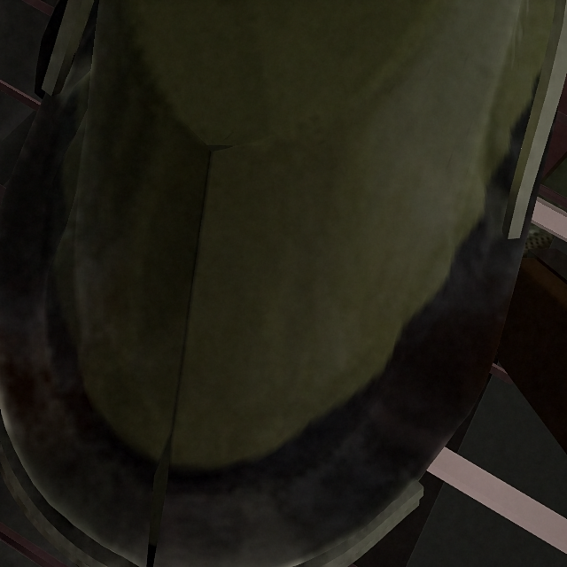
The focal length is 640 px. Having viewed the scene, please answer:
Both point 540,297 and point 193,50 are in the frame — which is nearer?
point 193,50

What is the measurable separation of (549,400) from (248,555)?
0.041m

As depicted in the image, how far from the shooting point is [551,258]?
0.080m

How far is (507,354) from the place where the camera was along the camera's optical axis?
0.275 feet

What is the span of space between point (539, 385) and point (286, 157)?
0.213 feet

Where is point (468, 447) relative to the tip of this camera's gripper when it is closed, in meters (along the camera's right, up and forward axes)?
(0.106, -0.087, 0.269)

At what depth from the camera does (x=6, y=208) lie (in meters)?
0.059

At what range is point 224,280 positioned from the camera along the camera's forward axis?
2.2cm

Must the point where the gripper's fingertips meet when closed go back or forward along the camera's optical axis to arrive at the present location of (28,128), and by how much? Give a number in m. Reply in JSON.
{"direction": "forward", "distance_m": 0.288}

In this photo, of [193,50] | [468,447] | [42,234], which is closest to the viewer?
[193,50]

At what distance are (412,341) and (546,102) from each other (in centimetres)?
2.0

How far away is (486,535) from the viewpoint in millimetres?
263

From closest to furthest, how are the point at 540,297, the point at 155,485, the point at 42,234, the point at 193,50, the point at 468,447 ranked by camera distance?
the point at 193,50, the point at 42,234, the point at 540,297, the point at 155,485, the point at 468,447

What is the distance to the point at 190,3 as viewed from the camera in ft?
0.061

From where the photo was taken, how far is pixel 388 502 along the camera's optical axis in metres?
0.056

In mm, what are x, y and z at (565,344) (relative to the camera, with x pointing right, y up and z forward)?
(30, -6, 67)

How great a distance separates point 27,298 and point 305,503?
0.025 m

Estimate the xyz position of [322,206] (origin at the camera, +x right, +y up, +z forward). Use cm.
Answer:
(0.1, 0.3, 2.1)

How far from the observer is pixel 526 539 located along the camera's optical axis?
0.229 meters

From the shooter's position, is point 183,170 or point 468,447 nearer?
point 183,170

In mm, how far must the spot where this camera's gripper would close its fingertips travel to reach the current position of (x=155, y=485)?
33

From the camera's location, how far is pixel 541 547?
0.706 ft

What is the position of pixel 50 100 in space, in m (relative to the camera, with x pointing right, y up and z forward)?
(-0.022, 0.017, 0.060)

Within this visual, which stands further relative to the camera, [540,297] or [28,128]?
[28,128]

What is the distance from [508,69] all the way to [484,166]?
1.0 cm

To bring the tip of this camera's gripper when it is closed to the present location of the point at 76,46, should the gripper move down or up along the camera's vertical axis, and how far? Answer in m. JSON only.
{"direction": "up", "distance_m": 0.024}

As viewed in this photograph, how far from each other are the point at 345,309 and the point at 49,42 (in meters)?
0.060
